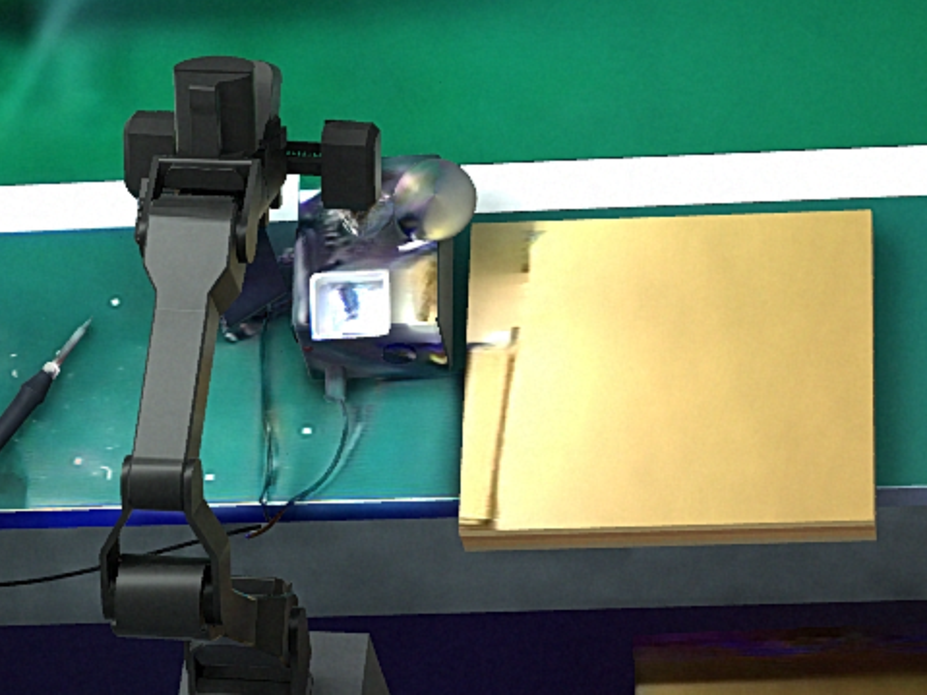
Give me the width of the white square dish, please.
approx. 0.06 m
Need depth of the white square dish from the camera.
approx. 3.52 m
